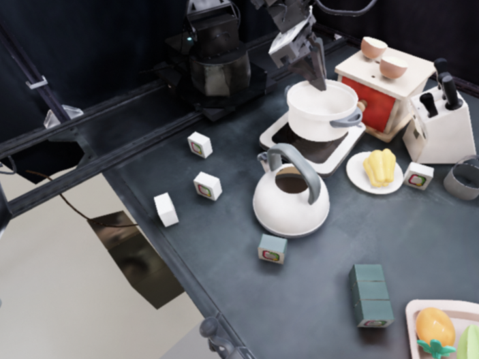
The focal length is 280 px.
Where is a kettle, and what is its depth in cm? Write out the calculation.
Position in the image: (299, 213)
Opposite edges: (290, 145), (290, 237)
Apparent span = 237 - 145 = 92 px
Physical span ≈ 14.0 cm
Distance = focal length × physical span / apparent span = 280 × 14.0 / 92 = 42.6 cm
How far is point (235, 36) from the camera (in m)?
0.594
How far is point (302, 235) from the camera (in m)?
0.428
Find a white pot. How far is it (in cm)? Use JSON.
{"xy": [317, 107], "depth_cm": 53.3}
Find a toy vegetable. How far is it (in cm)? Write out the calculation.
Position in the image: (386, 162)
Opposite edges: (377, 149), (381, 185)
Apparent span = √((381 - 377)² + (185 - 149)²) = 36 px
Physical span ≈ 6.3 cm
Distance = focal length × physical span / apparent span = 280 × 6.3 / 36 = 49.0 cm
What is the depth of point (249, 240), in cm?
43.2
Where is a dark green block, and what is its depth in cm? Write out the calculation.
Position in the image: (358, 291)
Opposite edges: (351, 295), (386, 287)
Apparent span = √((386 - 351)² + (295 - 287)²) = 36 px
Physical span ≈ 4.7 cm
Distance = focal length × physical span / apparent span = 280 × 4.7 / 36 = 36.6 cm
